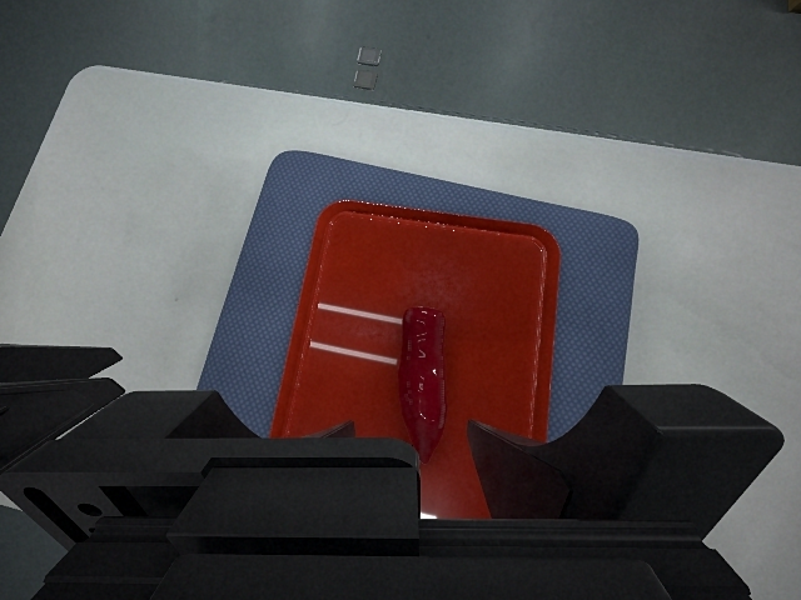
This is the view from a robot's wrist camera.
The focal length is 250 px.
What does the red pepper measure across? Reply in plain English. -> Width-wise, the red pepper comes in at 1.6 in.
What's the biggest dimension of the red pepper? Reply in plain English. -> The longest visible dimension of the red pepper is 5.1 in.
